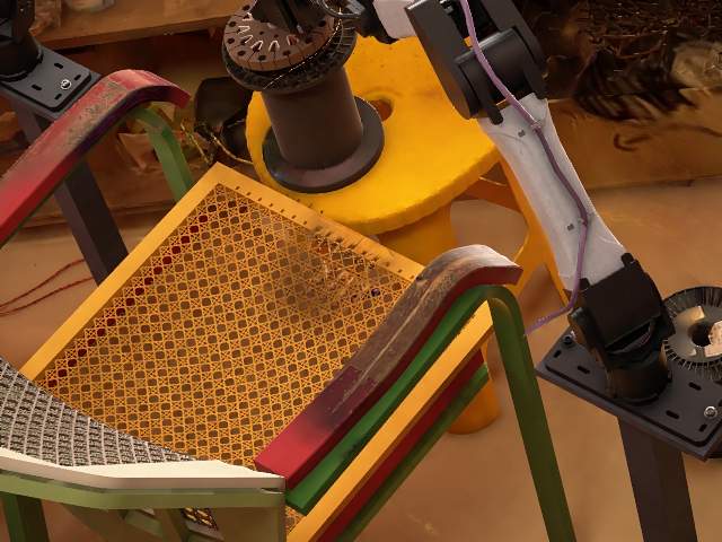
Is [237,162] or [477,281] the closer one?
[477,281]

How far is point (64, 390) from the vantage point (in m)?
2.79

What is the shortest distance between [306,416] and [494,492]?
2.484 ft

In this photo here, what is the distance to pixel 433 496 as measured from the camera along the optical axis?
3.14 metres

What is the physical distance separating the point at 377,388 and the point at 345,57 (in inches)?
19.36

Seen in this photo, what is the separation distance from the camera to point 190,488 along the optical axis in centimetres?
228.8

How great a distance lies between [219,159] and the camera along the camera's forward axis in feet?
11.31

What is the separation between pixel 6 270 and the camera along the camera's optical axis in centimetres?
353.7

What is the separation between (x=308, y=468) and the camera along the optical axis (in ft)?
7.85

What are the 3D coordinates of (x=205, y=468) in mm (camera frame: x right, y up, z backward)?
(-152, -192, -2330)

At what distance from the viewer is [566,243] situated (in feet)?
7.63

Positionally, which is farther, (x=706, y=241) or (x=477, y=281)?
(x=706, y=241)

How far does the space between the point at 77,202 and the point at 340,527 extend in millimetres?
694

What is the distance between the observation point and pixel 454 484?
10.316 feet

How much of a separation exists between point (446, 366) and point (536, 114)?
0.43 metres

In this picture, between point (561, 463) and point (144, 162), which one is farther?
point (144, 162)

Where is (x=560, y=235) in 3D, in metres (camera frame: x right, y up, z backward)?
(0.194, 0.035, -2.324)
